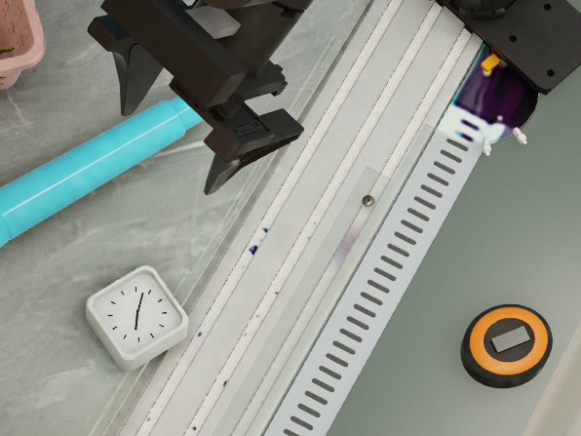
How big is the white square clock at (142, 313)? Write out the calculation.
Real size ~ 6.1 cm
Edge pixels: (100, 340), (173, 295)
Size in pixels = sqrt((173 - 100)**2 + (340 - 295)**2) = 86 px
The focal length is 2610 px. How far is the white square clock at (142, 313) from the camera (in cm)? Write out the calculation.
Distance from the camera = focal length * real size / size in pixels = 2610 * 6.1 / 86 = 185.1 cm
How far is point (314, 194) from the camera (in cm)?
196.1
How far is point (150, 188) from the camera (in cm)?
194.0
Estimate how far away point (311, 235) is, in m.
1.950
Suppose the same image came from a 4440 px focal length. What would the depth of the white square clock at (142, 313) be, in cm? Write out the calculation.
Distance from the camera = focal length * real size / size in pixels = 4440 * 6.1 / 86 = 314.9 cm
